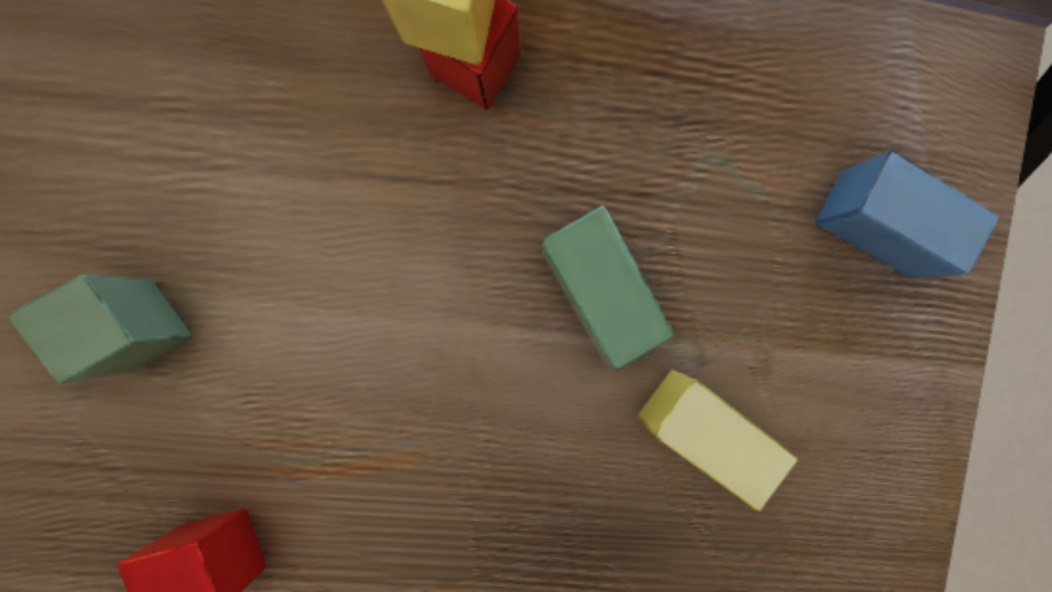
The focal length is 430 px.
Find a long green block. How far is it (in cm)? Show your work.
Position in the image: (614, 327)
Edges: (569, 223), (644, 355)
Span in the image = sqrt((644 - 569)**2 + (355 - 223)**2) = 152 px
Physical span ~ 6.0 cm
Distance = focal length * physical span / span in the image = 430 * 6.0 / 152 = 17.0 cm
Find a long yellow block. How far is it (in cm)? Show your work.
Position in the image: (756, 475)
Edges: (696, 466), (737, 411)
Span in the image = sqrt((737 - 696)**2 + (466 - 411)**2) = 69 px
Physical span ~ 2.9 cm
Distance = focal length * physical span / span in the image = 430 * 2.9 / 69 = 18.1 cm
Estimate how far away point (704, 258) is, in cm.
20.3
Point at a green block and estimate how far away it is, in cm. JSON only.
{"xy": [70, 335], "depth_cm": 15.2}
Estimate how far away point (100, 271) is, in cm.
17.7
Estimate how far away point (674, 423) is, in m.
0.178
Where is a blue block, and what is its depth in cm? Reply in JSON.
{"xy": [918, 243], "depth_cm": 18.3}
